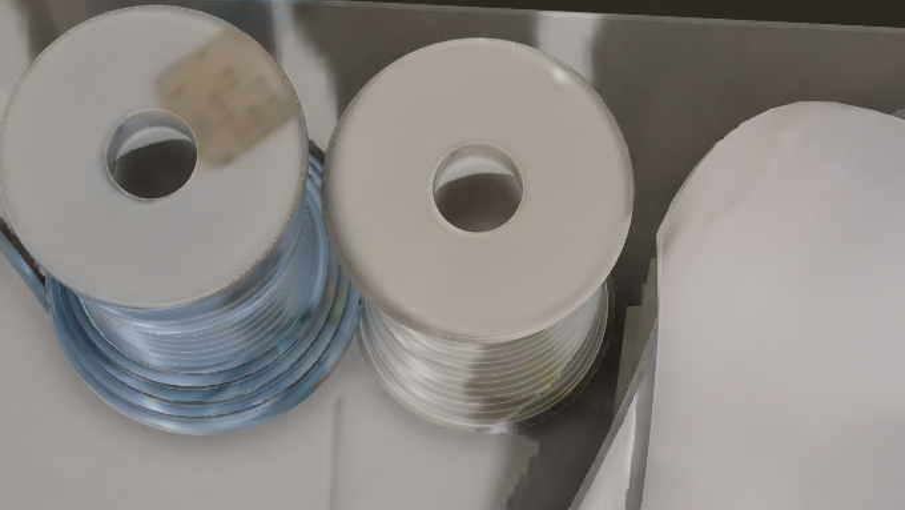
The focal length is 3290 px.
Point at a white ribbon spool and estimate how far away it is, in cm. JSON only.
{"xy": [499, 332], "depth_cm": 55.9}
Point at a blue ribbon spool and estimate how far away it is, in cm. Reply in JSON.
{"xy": [135, 227], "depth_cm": 56.2}
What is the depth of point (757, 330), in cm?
58.4
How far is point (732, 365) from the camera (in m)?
0.583
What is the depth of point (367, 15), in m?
0.681
